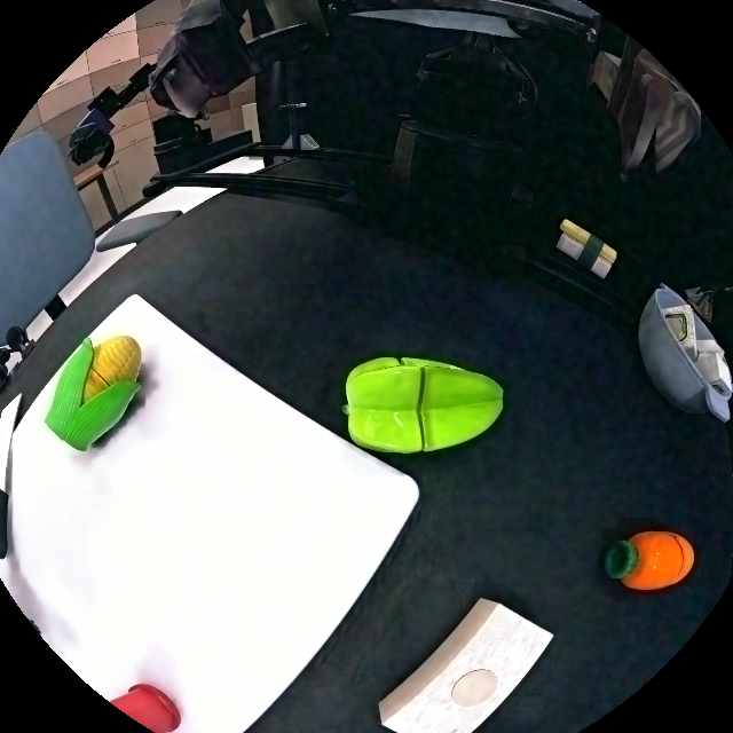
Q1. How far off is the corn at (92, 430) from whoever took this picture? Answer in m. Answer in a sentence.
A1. The camera's distance to the corn at (92, 430) comes out to 0.106 m.

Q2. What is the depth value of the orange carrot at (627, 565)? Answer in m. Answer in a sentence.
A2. The camera sees the orange carrot at (627, 565) at a depth of 0.077 m.

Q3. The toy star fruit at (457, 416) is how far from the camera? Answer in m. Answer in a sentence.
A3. The toy star fruit at (457, 416) appears at a camera distance of 0.118 m.

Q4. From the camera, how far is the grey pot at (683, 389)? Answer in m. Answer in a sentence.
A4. The estimated depth of the grey pot at (683, 389) from the camera is 0.124 m.

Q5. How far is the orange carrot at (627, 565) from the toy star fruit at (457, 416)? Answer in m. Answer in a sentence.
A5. The distance from the orange carrot at (627, 565) to the toy star fruit at (457, 416) is 0.124 m.

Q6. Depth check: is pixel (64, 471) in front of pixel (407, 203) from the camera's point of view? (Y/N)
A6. Y

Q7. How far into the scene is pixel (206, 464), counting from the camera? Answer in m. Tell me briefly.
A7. The distance between the lens and pixel (206, 464) is 0.123 m.

